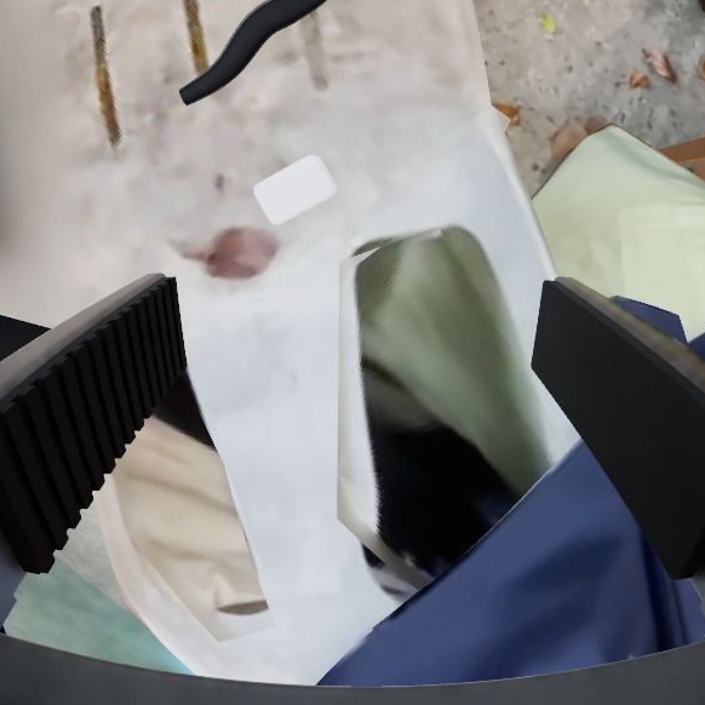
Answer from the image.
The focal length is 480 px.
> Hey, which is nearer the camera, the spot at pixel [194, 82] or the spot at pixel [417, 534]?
spot at pixel [194, 82]
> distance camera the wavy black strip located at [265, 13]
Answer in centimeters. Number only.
22
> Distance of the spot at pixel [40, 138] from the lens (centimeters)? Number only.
25
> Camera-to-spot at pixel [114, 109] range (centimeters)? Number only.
24
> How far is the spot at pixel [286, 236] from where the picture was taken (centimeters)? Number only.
27
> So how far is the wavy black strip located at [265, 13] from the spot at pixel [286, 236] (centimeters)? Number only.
13
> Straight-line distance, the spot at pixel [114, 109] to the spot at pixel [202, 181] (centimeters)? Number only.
8
